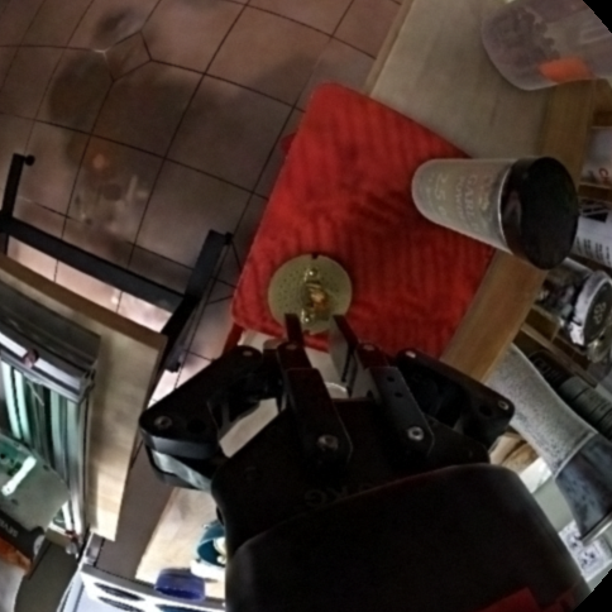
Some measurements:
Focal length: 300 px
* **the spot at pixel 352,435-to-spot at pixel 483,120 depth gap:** 9.4 cm.
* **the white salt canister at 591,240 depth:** 14.9 cm.
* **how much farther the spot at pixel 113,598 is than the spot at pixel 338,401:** 49.5 cm.
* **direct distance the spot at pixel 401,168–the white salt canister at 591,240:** 16.0 cm.
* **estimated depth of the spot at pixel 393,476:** 6.8 cm.
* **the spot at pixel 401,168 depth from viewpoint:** 18.2 cm.
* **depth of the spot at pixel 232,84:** 83.8 cm.
